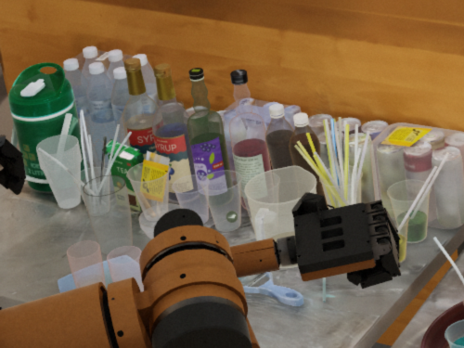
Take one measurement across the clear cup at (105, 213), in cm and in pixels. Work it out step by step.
True size ≈ 7.6 cm
Edge pixels: (90, 218), (129, 208)
Size in the image = sqrt((129 - 90)^2 + (218 - 208)^2) = 40 px
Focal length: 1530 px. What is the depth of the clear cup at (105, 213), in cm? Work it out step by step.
Distance from the camera = focal length * true size / size in the image = 1530 * 7.6 / 40 = 290.7 cm
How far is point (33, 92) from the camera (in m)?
3.078
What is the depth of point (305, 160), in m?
2.826
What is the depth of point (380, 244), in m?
2.375
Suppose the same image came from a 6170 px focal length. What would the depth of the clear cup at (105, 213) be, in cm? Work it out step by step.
Distance from the camera = focal length * true size / size in the image = 6170 * 7.6 / 40 = 1172.3 cm
